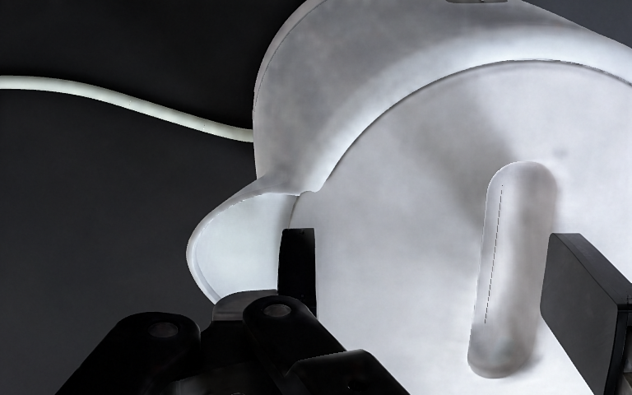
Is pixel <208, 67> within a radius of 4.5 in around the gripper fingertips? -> nope
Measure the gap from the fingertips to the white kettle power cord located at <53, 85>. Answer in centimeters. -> around 22.8 cm
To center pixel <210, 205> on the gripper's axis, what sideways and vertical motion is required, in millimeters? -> left: 74 mm / down: 55 mm
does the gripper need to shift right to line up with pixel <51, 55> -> nope
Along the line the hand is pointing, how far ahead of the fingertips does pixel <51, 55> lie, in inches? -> around 7.3 in
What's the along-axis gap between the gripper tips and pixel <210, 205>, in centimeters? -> around 18.7 cm
